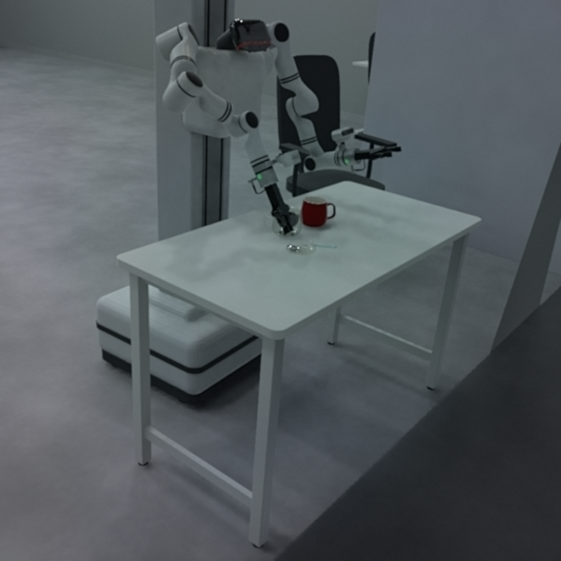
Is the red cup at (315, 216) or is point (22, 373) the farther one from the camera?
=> point (22, 373)
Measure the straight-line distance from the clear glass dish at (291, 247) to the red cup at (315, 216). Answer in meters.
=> around 0.23 metres
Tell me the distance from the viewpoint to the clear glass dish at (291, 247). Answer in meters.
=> around 1.93 metres
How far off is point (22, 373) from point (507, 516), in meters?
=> around 1.84 metres
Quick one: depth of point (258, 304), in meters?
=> around 1.62 metres
